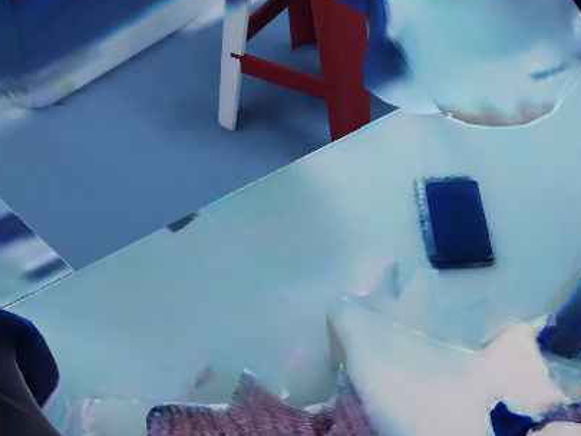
Tell me how far into the scene the dark blue phone seen at [456, 210] sits, measured from the camera.
=> The camera depth at the dark blue phone seen at [456, 210] is 1.91 meters.
The surface at [231, 413] further away than the surface at [317, 227]?
=> No
Distance between the surface at [33, 412] and the dark blue phone seen at [456, 210] please
=> The surface at [33, 412] and the dark blue phone seen at [456, 210] sit about 0.61 meters from each other.
how far away is the surface at [474, 342] from the camera in this shot
=> The z-distance from the camera to the surface at [474, 342] is 1.70 meters.
Distance between the surface at [426, 386] and the surface at [474, 342] please
=> Going straight from the surface at [426, 386] to the surface at [474, 342] covers 0.11 meters.
What's the distance from my viewpoint to the surface at [564, 347]?
=> The distance from the camera to the surface at [564, 347] is 1.71 meters.
i need the depth for the surface at [426, 386]
=> From where the picture was taken, the surface at [426, 386] is about 1.62 meters away.
